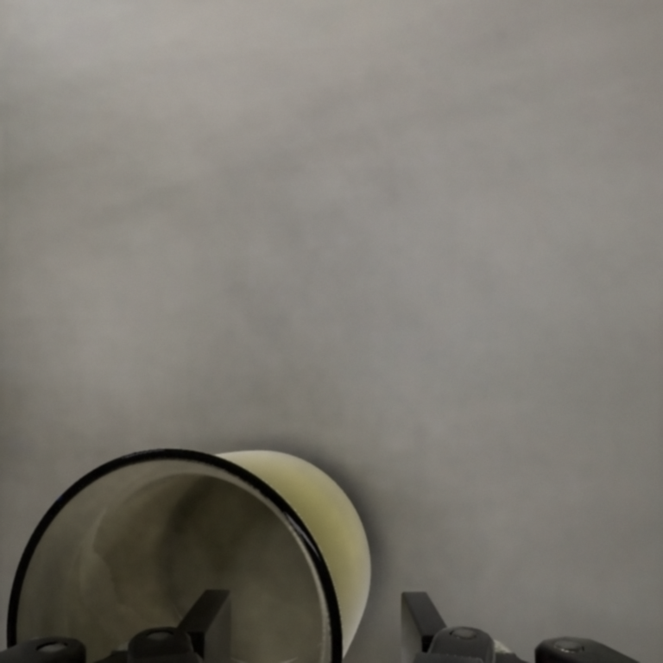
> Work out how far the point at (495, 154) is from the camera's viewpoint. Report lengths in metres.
Somewhere near 0.247 m.
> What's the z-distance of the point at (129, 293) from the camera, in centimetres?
Roughly 27.5 cm from the viewpoint.
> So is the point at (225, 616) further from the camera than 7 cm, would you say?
yes
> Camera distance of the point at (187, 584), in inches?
About 9.5 in from the camera.
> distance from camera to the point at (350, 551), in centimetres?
Roughly 19.9 cm from the viewpoint.
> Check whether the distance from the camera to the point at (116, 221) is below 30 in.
yes
